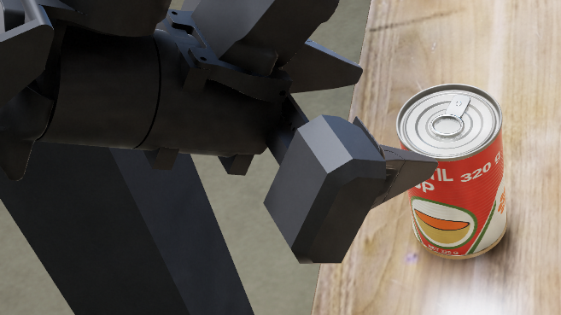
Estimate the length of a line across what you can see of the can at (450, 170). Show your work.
Physical span ≈ 12.0 cm
Edges: (447, 83), (455, 259)
Apparent span = √((455 − 447)² + (259 − 83)²) = 176 px
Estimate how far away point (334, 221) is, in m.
0.449
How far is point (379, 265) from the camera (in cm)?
69.7
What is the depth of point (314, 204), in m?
0.443
